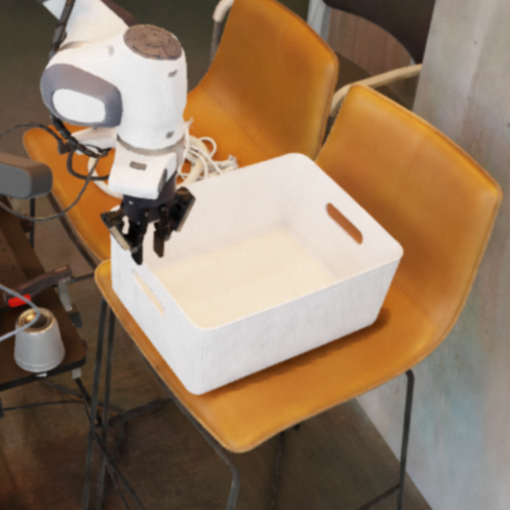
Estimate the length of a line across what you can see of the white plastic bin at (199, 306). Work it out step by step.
Actual span: about 41.7 cm
Edges: (131, 314), (371, 217)
Apparent span = sqrt((371 - 131)^2 + (314 - 217)^2) = 259 px
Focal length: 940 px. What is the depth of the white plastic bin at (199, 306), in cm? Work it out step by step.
Depth = focal length * actual span / apparent span = 940 * 41.7 / 259 = 151.3 cm
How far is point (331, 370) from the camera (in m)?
1.46
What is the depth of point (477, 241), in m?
1.42
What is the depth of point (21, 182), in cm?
84.0
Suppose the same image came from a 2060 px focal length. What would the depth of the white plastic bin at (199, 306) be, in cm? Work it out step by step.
Depth = focal length * actual span / apparent span = 2060 * 41.7 / 259 = 331.7 cm
